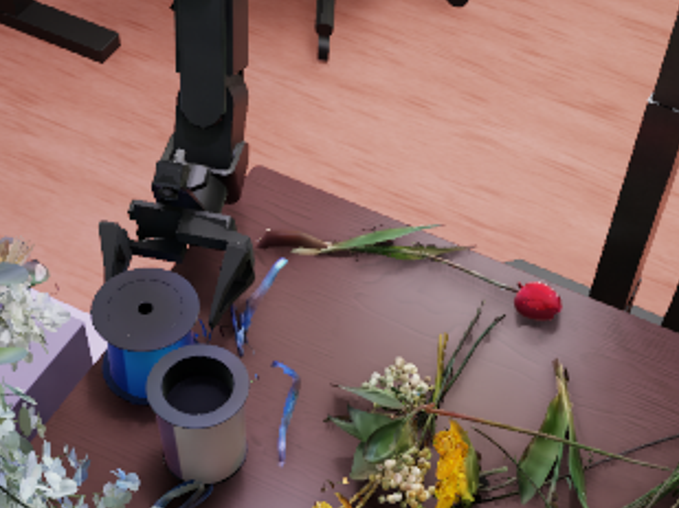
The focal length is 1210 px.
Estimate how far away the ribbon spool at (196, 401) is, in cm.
108.5
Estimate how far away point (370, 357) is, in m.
1.19
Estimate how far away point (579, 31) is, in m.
2.74
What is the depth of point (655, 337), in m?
1.23
